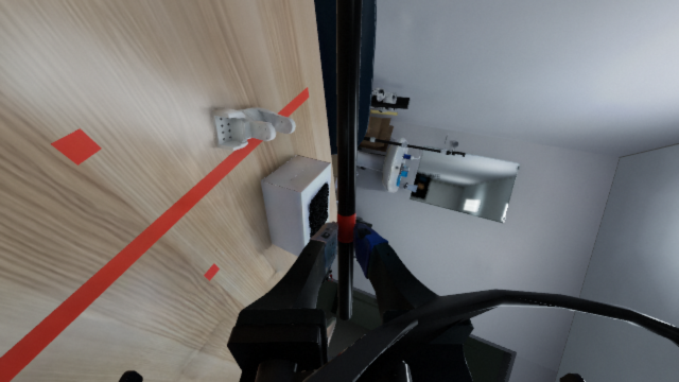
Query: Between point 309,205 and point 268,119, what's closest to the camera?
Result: point 268,119
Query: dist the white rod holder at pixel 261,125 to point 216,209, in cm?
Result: 13
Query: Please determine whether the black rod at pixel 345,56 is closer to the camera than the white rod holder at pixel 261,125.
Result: yes
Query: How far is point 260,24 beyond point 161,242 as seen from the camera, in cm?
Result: 5
